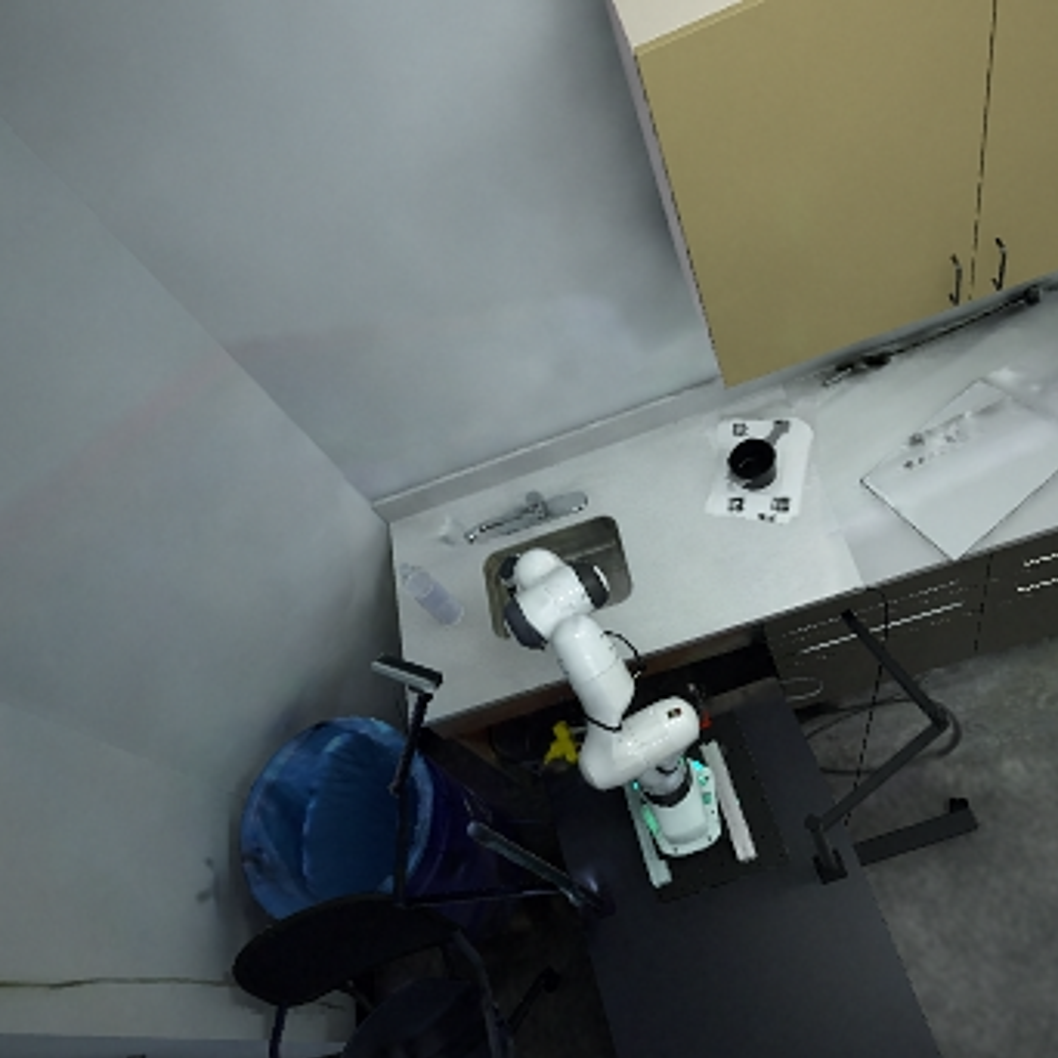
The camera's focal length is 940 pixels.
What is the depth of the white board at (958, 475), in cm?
225.2
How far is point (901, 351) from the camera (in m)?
2.363
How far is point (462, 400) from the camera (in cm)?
231.6
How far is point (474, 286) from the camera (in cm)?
201.6
